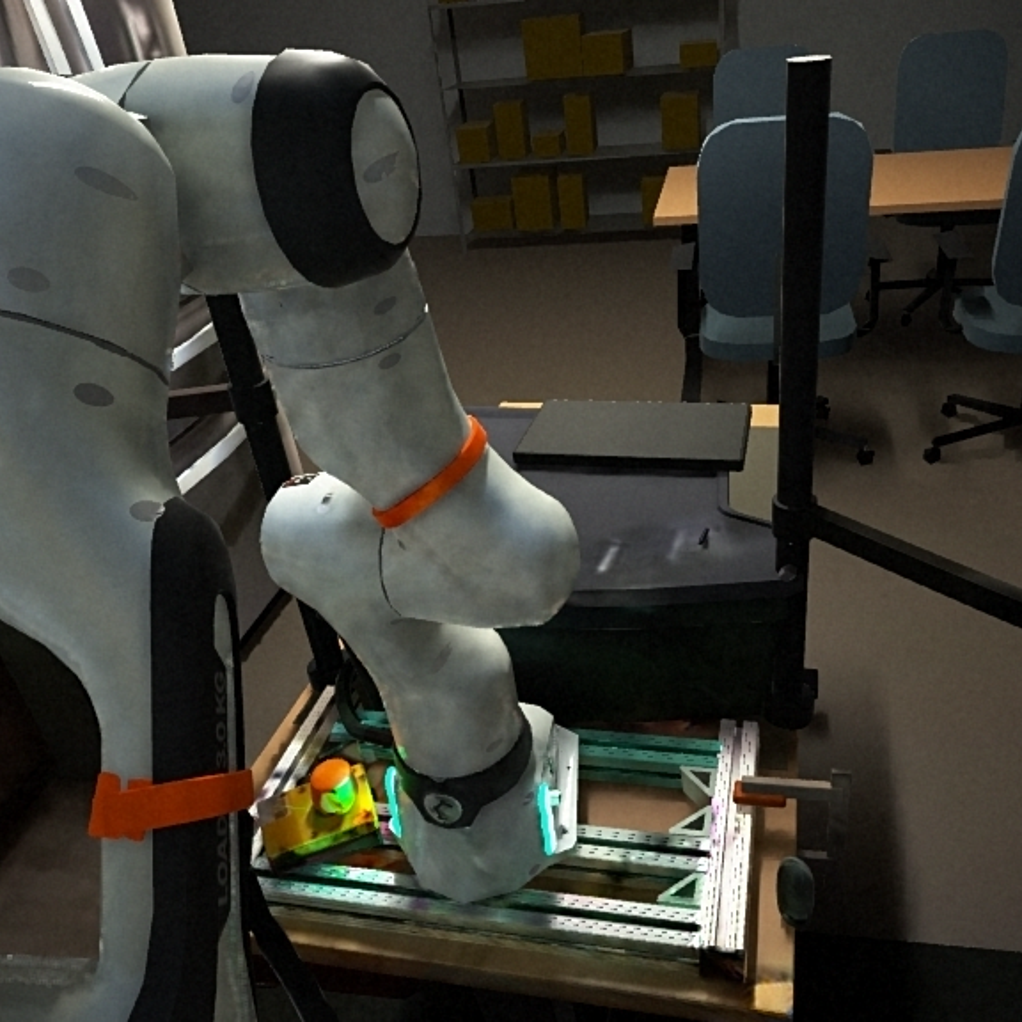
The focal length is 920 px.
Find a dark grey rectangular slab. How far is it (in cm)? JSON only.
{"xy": [627, 437], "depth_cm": 119.8}
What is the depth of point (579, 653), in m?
1.004
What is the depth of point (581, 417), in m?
1.263
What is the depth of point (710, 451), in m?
1.144
